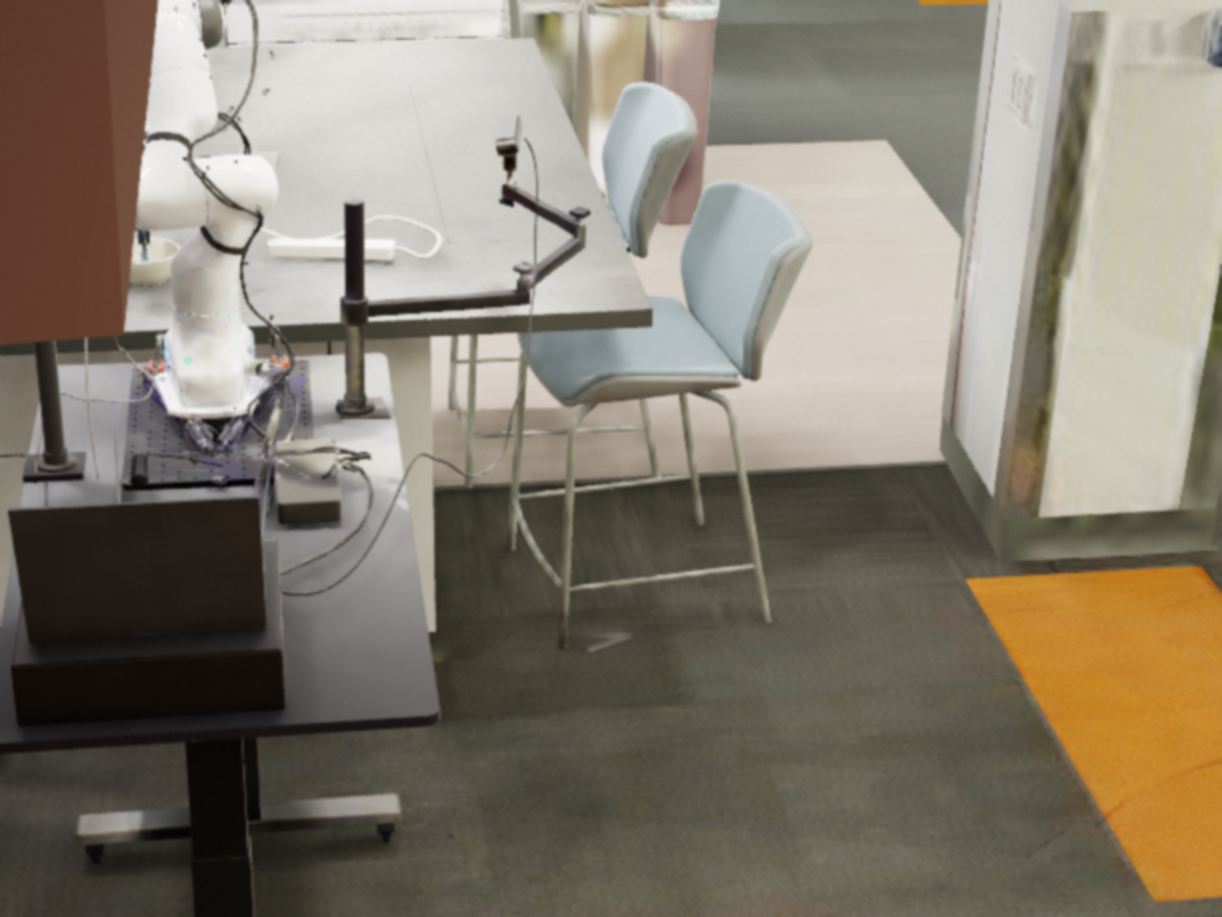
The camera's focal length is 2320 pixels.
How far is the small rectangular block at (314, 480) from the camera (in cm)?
360.9
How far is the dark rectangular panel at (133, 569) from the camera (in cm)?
293.1
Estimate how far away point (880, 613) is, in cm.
532.2
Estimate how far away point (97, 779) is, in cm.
467.9
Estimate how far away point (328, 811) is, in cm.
443.2
